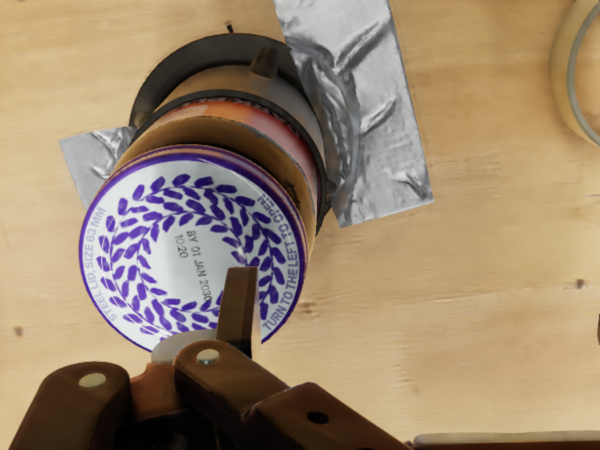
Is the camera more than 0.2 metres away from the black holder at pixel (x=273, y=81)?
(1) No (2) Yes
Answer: 2
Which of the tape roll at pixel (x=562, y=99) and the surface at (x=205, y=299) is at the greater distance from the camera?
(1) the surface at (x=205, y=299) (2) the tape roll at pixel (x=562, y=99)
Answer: 2
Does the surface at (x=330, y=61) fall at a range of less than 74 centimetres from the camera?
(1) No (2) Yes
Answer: 2
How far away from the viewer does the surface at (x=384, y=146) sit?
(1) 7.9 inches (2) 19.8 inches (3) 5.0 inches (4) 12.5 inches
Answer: 4
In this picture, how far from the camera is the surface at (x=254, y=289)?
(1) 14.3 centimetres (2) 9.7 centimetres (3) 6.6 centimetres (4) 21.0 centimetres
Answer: 1
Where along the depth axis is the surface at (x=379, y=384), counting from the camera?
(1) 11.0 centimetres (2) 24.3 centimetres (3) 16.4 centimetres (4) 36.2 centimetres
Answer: 4
